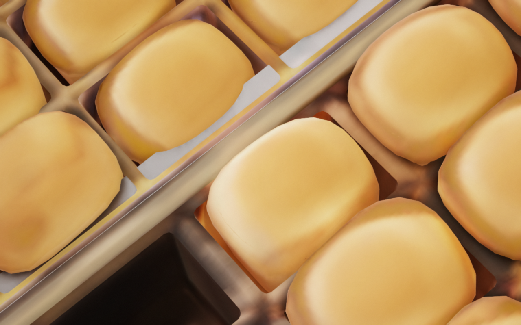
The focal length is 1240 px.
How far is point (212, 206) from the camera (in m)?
0.424
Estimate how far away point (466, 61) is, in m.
0.429
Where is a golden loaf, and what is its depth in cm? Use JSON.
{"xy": [260, 226], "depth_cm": 41.3}
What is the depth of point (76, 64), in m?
0.464
